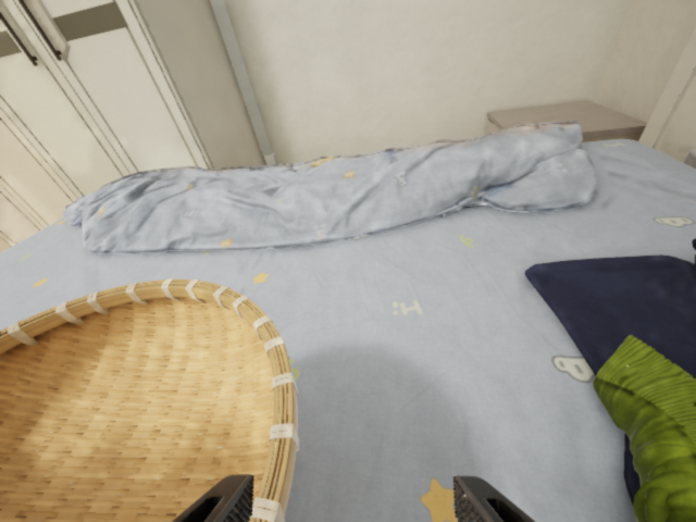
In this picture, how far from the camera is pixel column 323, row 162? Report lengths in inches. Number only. 34.9
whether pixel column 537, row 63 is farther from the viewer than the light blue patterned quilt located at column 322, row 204 Yes.
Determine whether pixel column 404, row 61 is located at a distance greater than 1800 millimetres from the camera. No.
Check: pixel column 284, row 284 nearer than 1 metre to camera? Yes.
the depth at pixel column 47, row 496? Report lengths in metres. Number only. 0.189
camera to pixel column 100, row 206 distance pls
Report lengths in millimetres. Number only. 894
